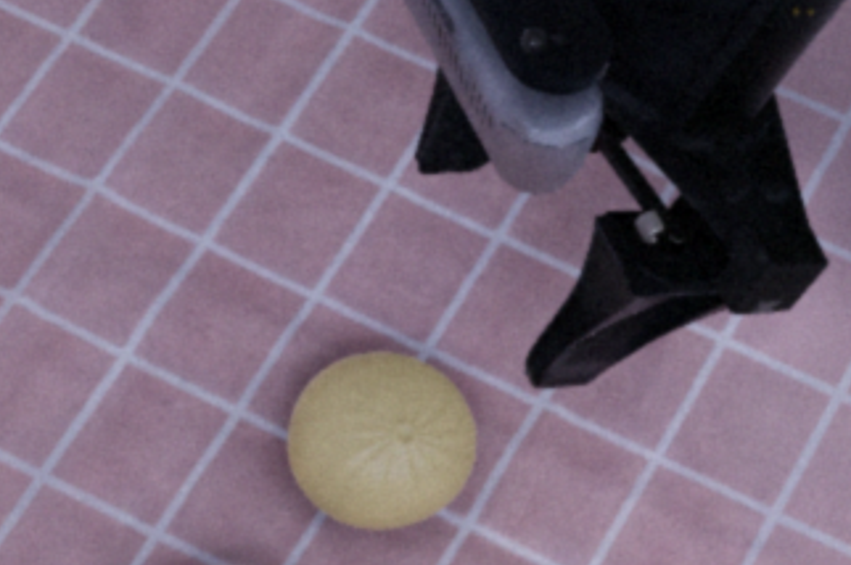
Question: For a two-finger grasp, how wide is the yellow bun at (x=360, y=458)? Use inches.
Answer: For the yellow bun at (x=360, y=458), the width is 2 in.

Question: Depth of the yellow bun at (x=360, y=458) from the viewer? Use inches.
Answer: Judging by eye, the yellow bun at (x=360, y=458) is 29 in from the camera.

